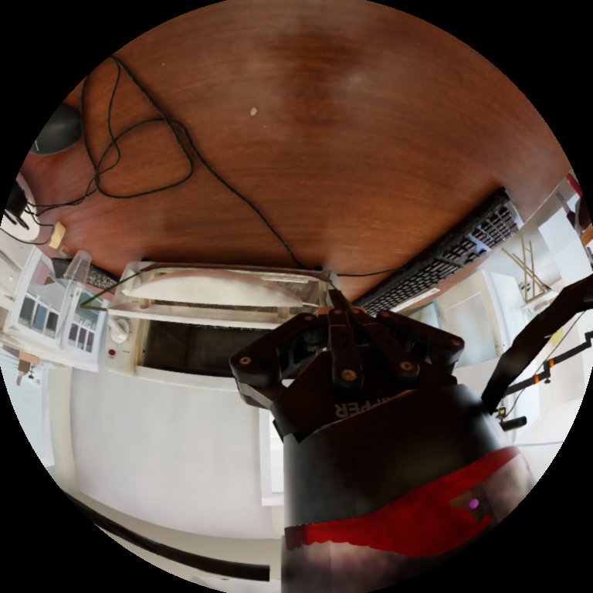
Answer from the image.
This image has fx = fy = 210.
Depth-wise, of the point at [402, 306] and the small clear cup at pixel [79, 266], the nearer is the small clear cup at pixel [79, 266].
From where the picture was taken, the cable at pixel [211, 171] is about 6.9 inches away.
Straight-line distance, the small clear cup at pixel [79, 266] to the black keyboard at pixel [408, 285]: 25.5 inches.
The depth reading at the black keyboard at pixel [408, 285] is 14.9 inches.
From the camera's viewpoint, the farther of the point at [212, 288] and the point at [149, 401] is the point at [149, 401].
